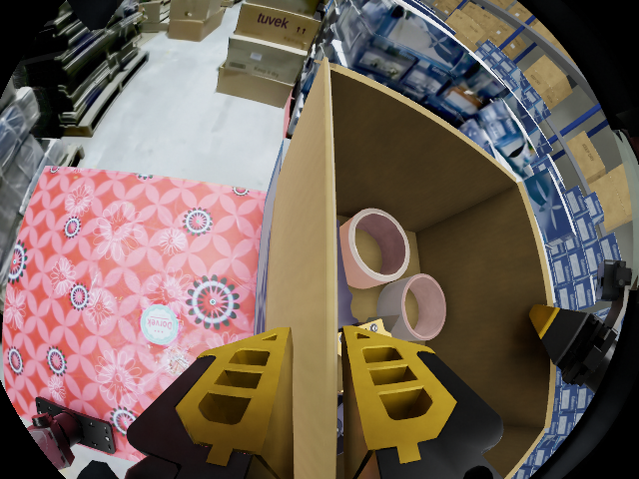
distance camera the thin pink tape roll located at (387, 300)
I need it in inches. Around 11 inches.
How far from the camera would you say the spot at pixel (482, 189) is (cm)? Close to 24 centimeters.
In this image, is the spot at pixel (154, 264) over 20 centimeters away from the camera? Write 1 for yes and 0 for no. 1
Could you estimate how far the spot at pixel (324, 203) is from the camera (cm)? I'd say 8 centimeters.
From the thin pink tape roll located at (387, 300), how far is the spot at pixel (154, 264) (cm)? Straight line: 41 centimeters.
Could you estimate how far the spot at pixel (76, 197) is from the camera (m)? Depth: 0.33 meters.
